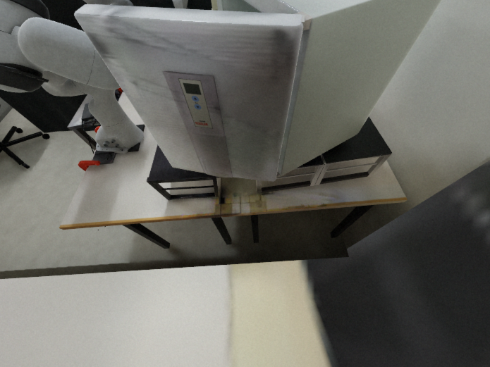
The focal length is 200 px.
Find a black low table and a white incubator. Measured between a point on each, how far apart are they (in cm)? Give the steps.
Black low table: at (163, 166), depth: about 72.8 cm
White incubator: at (231, 87), depth: about 35.9 cm
Difference in the image plane: about 30.7 cm
Depth difference = 72.8 - 35.9 = 36.9 cm
Straight-line distance = sqrt(difference in the image plane^2 + depth difference^2) = sqrt(30.7^2 + 36.9^2) = 48.0 cm
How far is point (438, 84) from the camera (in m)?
0.64
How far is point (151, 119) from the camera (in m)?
0.47
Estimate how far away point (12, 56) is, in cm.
41.0
